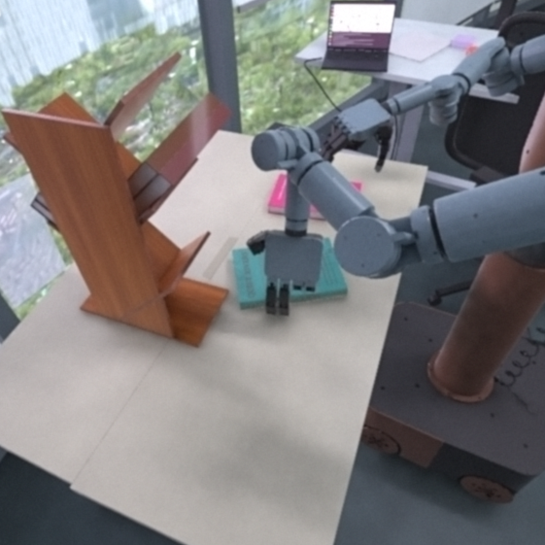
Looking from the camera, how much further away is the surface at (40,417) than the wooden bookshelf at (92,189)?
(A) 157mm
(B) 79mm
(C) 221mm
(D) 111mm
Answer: (A)
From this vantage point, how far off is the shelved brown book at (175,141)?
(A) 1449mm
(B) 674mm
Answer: (B)
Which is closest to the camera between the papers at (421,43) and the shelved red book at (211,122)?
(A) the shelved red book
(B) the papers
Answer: (A)
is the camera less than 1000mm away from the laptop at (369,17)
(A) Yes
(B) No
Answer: (B)
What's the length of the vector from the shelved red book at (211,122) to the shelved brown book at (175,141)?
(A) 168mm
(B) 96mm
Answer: (B)
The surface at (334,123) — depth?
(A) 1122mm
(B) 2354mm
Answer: (A)
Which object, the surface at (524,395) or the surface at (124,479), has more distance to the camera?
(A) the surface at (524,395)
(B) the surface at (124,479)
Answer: (A)
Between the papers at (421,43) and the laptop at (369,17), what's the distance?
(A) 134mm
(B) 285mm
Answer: (B)
